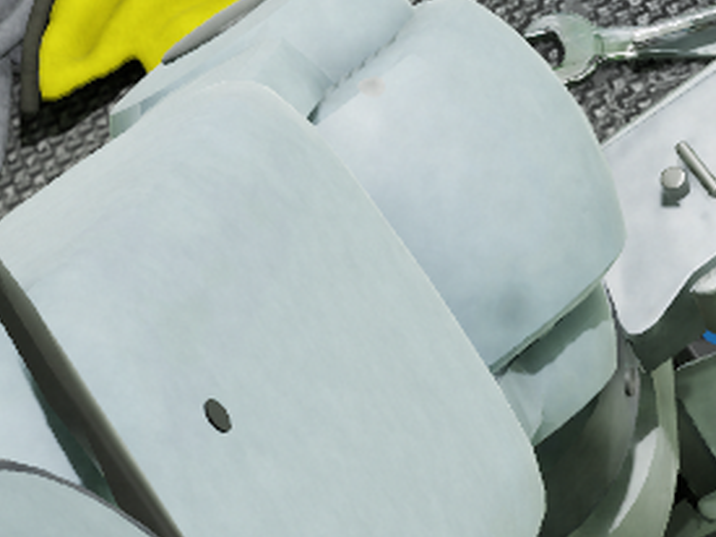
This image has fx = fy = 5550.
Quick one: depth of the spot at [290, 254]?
89.8 centimeters
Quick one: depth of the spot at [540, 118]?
101.6 centimeters
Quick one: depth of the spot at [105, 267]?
84.5 centimeters
